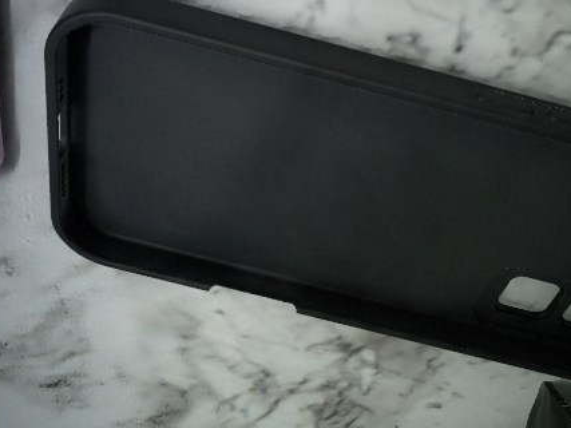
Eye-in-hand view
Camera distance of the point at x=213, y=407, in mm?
259 millimeters
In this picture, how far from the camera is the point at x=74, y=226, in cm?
19.2 centimeters
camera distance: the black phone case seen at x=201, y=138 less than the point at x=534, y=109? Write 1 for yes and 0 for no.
0
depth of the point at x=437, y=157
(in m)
0.163 meters
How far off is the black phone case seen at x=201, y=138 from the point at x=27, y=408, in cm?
15.4 centimeters
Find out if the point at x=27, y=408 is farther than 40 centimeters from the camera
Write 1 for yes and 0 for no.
0
